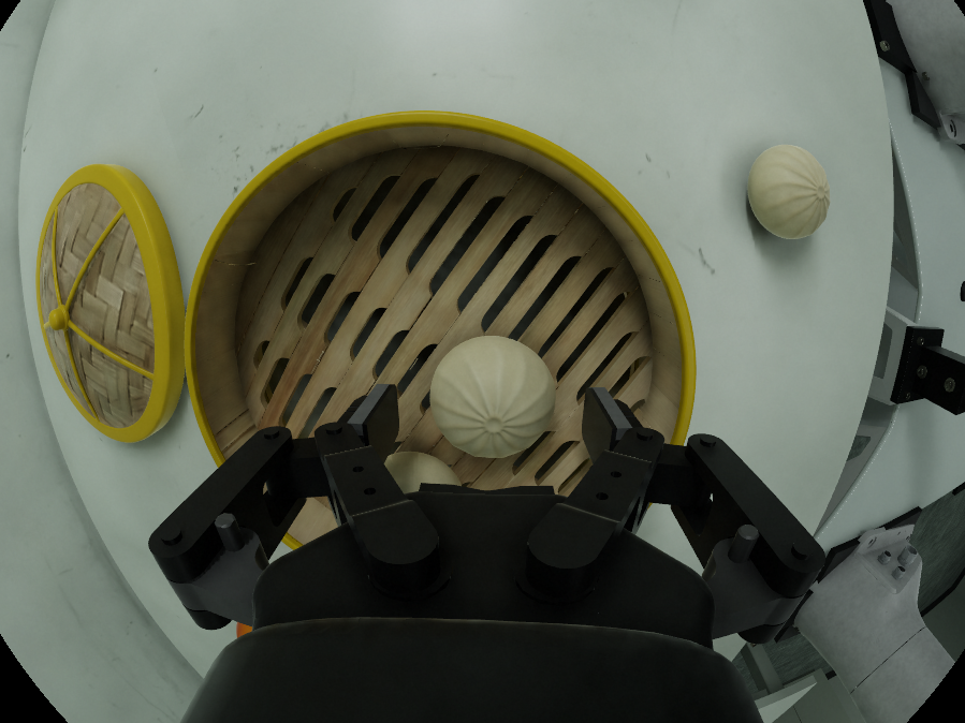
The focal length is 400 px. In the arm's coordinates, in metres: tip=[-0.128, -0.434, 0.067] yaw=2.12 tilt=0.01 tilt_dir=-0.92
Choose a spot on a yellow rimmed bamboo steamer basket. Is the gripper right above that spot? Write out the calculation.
Yellow rimmed bamboo steamer basket: pixel (222, 324)
Where the gripper would land: (491, 384)
Offset right in the picture: about -0.130 m
Offset up in the picture: about 0.029 m
Picture right, in the arm's axes = (cos(yaw), sin(yaw)) = (cos(2.12), sin(2.12)) = (-0.522, 0.853)
Picture up, in the arm's axes = (-sin(yaw), cos(yaw)) = (-0.853, -0.522)
Move = offset right * picture right + offset up * picture up = -0.130 * (-0.522, 0.853) + 0.029 * (-0.853, -0.522) = (0.043, -0.126) m
New position = tip + move = (-0.128, -0.434) + (0.043, -0.126) = (-0.085, -0.560) m
Length of the move = sqrt(0.043^2 + (-0.126)^2) = 0.133 m
Lined up (within 0.02 m)? 0.133 >= 0.02, so no
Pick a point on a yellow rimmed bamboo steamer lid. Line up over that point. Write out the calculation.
Yellow rimmed bamboo steamer lid: pixel (94, 280)
Where the gripper would land: (491, 384)
Offset right in the picture: about -0.263 m
Offset up in the picture: about 0.055 m
Picture right, in the arm's axes = (cos(yaw), sin(yaw)) = (cos(2.12), sin(2.12)) = (-0.522, 0.853)
Picture up, in the arm's axes = (-sin(yaw), cos(yaw)) = (-0.853, -0.522)
Move = offset right * picture right + offset up * picture up = -0.263 * (-0.522, 0.853) + 0.055 * (-0.853, -0.522) = (0.090, -0.253) m
New position = tip + move = (-0.128, -0.434) + (0.090, -0.253) = (-0.038, -0.687) m
Length of the move = sqrt(0.090^2 + (-0.253)^2) = 0.269 m
Lined up already (within 0.02 m)? 0.269 >= 0.02, so no
